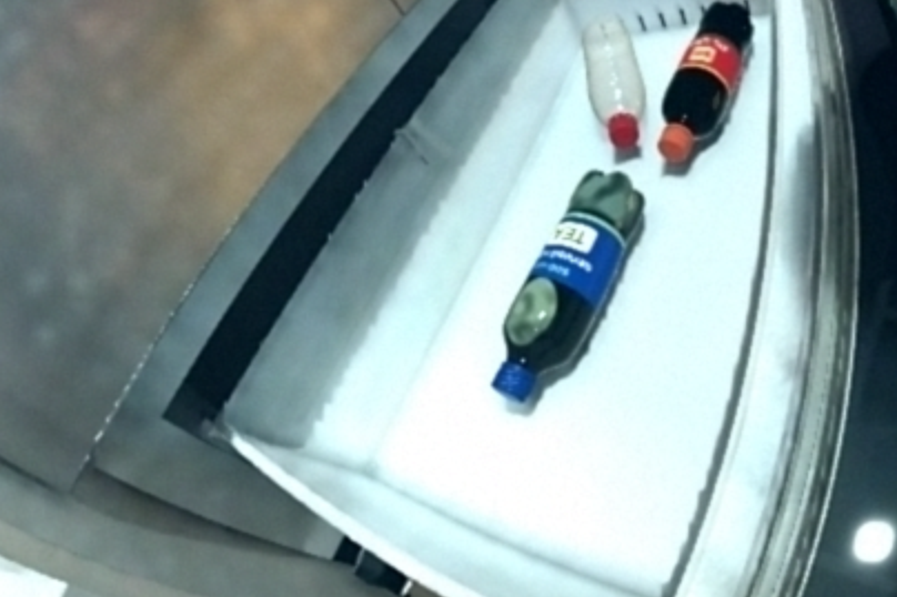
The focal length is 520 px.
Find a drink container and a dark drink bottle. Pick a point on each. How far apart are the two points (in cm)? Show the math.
Drink container: pixel (585, 236), depth ≈ 38.8 cm
Dark drink bottle: pixel (696, 96), depth ≈ 42.3 cm
Difference across the image ≈ 17.3 cm
Depth difference = 42.3 - 38.8 = 3.5 cm
Total distance = √(difference across the image² + depth difference²) = √(17.3² + 3.5²) = 17.7 cm
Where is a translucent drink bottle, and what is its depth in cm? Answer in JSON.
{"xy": [616, 43], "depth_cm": 54.9}
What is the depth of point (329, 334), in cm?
40.5
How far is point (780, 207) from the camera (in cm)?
15.6
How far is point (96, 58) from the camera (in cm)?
21.9
